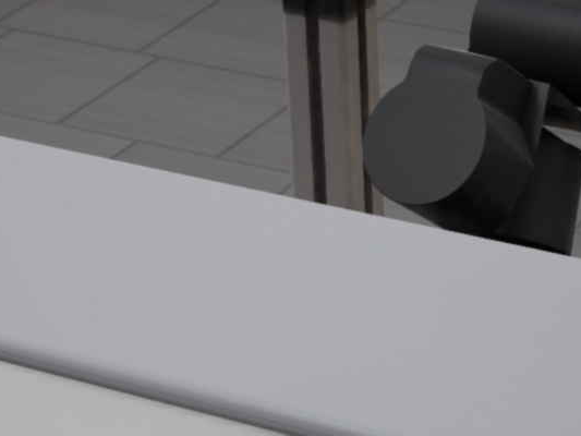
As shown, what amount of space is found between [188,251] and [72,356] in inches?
3.31

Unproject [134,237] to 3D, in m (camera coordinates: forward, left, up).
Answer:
(1.024, 0.057, -0.007)

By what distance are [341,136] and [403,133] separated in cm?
36.8

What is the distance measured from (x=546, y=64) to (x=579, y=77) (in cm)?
1.6

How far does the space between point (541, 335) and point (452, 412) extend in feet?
0.20

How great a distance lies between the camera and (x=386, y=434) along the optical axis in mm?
887

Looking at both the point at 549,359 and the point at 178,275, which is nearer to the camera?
the point at 549,359

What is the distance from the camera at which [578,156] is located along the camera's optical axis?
1.22 meters

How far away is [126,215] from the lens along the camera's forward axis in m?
1.04

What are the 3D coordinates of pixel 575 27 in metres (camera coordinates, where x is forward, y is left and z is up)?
(1.206, -0.123, 0.082)

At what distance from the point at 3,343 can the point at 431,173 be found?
254 mm

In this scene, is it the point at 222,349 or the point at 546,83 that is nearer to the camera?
the point at 222,349

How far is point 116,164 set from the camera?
3.553ft

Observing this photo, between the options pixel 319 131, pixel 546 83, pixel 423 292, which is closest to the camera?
pixel 423 292

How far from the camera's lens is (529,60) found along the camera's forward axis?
1220 millimetres

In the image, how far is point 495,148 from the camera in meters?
1.15

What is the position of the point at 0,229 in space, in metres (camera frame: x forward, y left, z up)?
(1.035, 0.108, -0.004)

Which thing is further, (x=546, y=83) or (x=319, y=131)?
(x=319, y=131)

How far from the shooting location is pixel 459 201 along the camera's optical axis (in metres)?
1.15

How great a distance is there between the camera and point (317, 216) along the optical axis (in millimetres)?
1032

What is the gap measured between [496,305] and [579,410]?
0.254ft

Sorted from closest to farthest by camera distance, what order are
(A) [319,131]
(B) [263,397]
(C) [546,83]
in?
(B) [263,397]
(C) [546,83]
(A) [319,131]

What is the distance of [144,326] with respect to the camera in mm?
961
